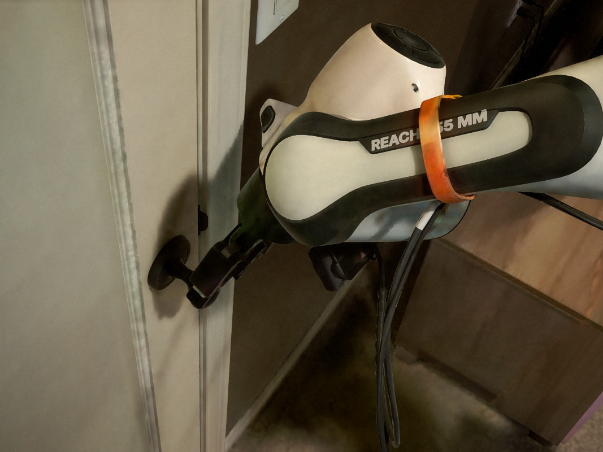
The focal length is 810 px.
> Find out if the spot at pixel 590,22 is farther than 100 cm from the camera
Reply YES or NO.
YES
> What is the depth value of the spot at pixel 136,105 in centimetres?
approximately 65.5 cm
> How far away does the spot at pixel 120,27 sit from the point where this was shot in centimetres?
approximately 58.0 cm
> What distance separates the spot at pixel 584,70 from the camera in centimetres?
approximately 47.7 cm
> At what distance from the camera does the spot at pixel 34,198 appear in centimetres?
approximately 61.8 cm
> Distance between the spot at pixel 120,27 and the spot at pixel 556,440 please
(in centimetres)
approximately 143.1 cm
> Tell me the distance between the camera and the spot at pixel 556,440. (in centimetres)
approximately 170.1 cm
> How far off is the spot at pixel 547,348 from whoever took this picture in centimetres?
approximately 152.9 cm
